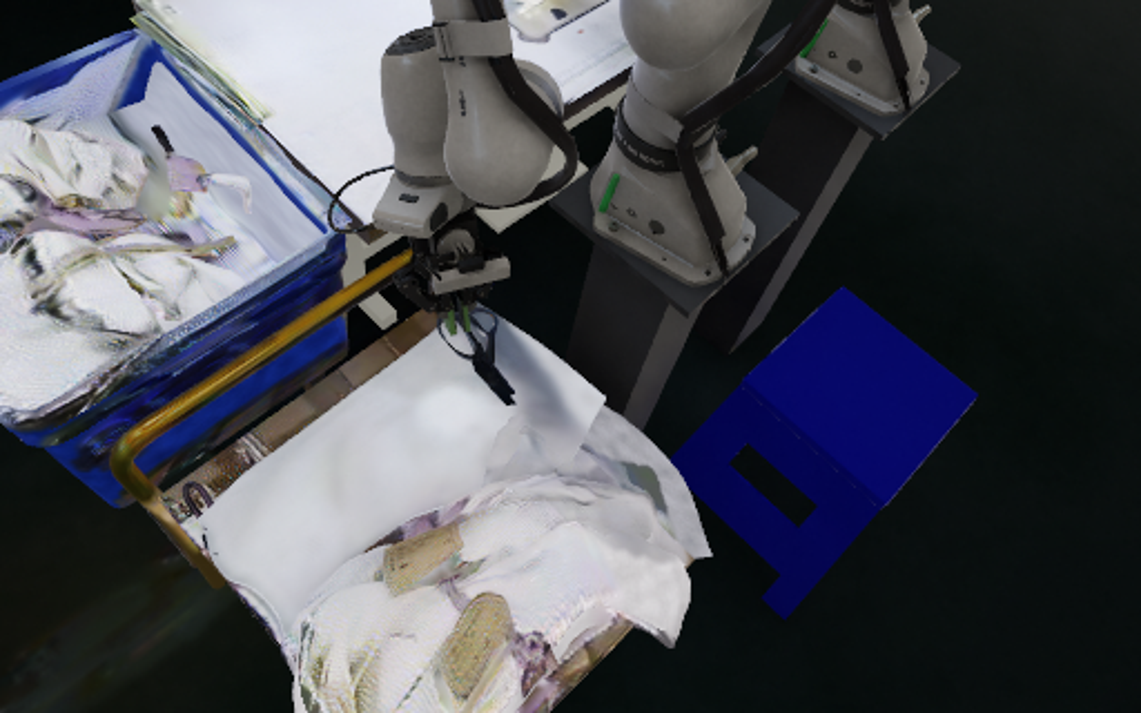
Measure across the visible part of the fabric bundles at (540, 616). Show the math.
True span: about 48.7 cm
Edges: (291, 690), (686, 573)
Span in pixels = sqrt((686 - 291)^2 + (690 - 573)^2) = 412 px
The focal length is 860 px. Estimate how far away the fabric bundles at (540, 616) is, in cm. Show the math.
Depth = focal length * true span / span in pixels = 860 * 48.7 / 412 = 101.7 cm
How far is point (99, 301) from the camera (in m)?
0.954
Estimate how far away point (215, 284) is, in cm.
104.9
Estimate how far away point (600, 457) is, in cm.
121.9
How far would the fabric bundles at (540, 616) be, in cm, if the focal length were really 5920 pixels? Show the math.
Depth = focal length * true span / span in pixels = 5920 * 48.7 / 412 = 699.8 cm
